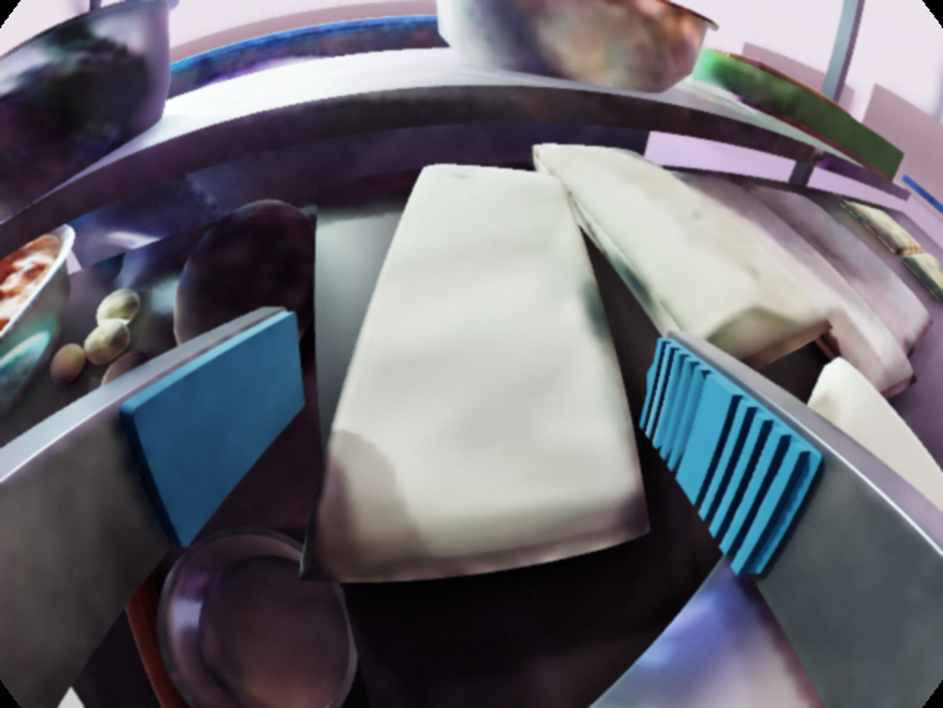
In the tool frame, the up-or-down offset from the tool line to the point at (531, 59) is 15.2 centimeters up.
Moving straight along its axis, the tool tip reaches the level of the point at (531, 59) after 20.2 centimeters.
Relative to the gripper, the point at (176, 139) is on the left.
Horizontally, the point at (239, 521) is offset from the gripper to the left.
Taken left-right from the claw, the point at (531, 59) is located 3.6 centimeters right.
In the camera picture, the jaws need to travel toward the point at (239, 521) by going down.
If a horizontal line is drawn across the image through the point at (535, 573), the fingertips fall above it.
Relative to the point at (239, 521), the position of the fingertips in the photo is higher.
